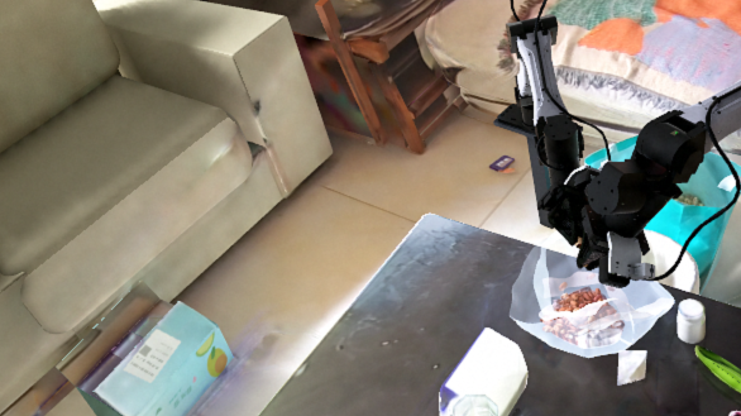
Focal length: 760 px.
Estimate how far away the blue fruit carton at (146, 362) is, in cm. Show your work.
Physical size ≈ 32.6 cm
Opposite edges: (99, 322), (195, 403)
Size in the image = √((195 − 99)² + (403 − 322)²) = 126 px
Depth = focal length × physical size / size in the image = 760 × 32.6 / 126 = 196.6 cm
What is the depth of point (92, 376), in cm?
189.5
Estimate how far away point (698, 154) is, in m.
1.054
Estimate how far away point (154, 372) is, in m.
1.824
